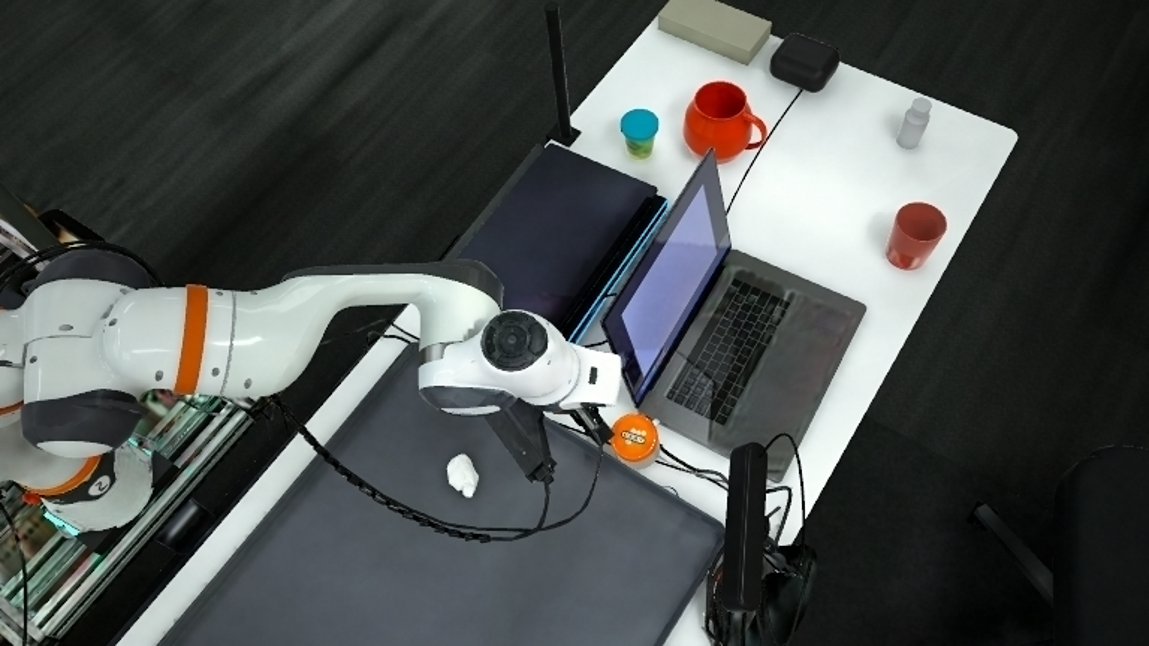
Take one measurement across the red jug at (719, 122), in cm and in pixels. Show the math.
Actual span ≈ 14.4 cm
Edge pixels: (701, 86), (736, 156)
Span in pixels = √((736 - 701)² + (156 - 86)²) = 78 px
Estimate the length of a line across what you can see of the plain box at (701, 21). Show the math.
Actual span ≈ 22.1 cm
Edge pixels: (664, 7), (762, 45)
Span in pixels = √((762 - 664)² + (45 - 7)²) = 105 px
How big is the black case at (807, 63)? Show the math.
Actual span ≈ 12.1 cm
Edge pixels: (775, 50), (833, 74)
Span in pixels = √((833 - 775)² + (74 - 50)²) = 63 px
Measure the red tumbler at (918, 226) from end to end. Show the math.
Actual span ≈ 11.7 cm
Edge pixels: (898, 267), (930, 204)
Span in pixels = √((930 - 898)² + (267 - 204)²) = 71 px
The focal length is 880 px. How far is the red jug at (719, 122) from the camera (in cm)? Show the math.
Distance = focal length × actual span / span in pixels = 880 × 14.4 / 78 = 162.5 cm
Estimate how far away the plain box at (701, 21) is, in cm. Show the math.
Distance = focal length × actual span / span in pixels = 880 × 22.1 / 105 = 185.2 cm
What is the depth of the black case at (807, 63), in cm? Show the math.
Distance = focal length × actual span / span in pixels = 880 × 12.1 / 63 = 169.0 cm
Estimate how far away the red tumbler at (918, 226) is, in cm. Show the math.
Distance = focal length × actual span / span in pixels = 880 × 11.7 / 71 = 145.0 cm
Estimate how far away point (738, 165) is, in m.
1.665
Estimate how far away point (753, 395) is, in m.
1.418
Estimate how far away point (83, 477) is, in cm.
125.6
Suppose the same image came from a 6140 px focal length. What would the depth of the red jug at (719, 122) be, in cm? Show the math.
Distance = focal length × actual span / span in pixels = 6140 × 14.4 / 78 = 1133.5 cm
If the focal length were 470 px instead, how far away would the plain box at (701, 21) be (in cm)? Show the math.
Distance = focal length × actual span / span in pixels = 470 × 22.1 / 105 = 98.9 cm
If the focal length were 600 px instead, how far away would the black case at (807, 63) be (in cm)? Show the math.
Distance = focal length × actual span / span in pixels = 600 × 12.1 / 63 = 115.2 cm
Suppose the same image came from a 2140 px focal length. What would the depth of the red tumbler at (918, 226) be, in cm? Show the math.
Distance = focal length × actual span / span in pixels = 2140 × 11.7 / 71 = 352.6 cm
